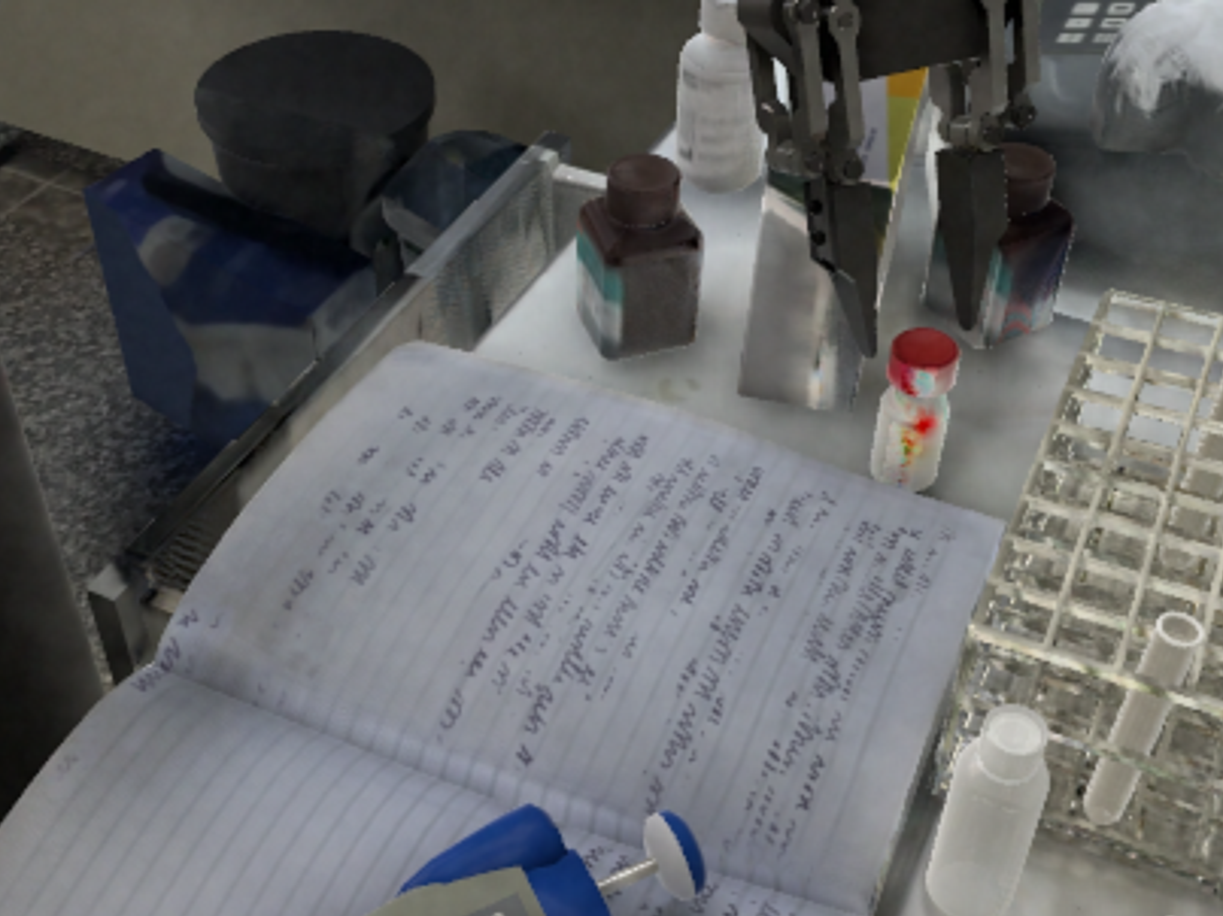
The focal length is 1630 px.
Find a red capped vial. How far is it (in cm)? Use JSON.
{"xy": [902, 420], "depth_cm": 54.7}
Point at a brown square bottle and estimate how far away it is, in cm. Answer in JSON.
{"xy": [660, 301], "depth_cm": 60.6}
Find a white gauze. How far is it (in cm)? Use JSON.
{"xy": [1188, 65], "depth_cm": 57.2}
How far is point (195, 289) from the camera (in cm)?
174.0
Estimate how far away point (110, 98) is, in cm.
229.0
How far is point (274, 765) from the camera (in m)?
0.46
